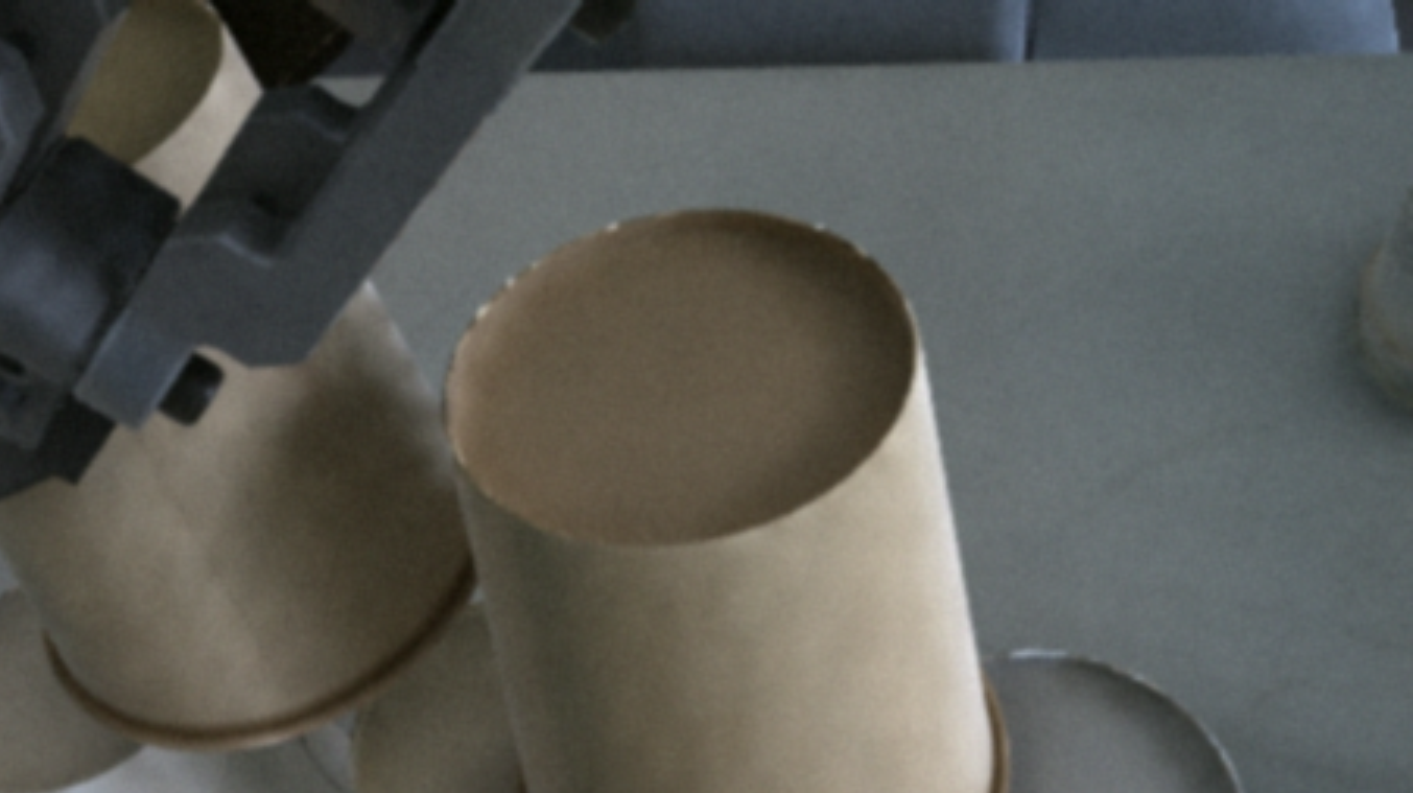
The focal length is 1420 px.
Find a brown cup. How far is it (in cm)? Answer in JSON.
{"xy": [791, 587], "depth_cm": 14.0}
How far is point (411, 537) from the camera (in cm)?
19.7
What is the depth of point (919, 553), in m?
0.152
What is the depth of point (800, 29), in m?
0.683
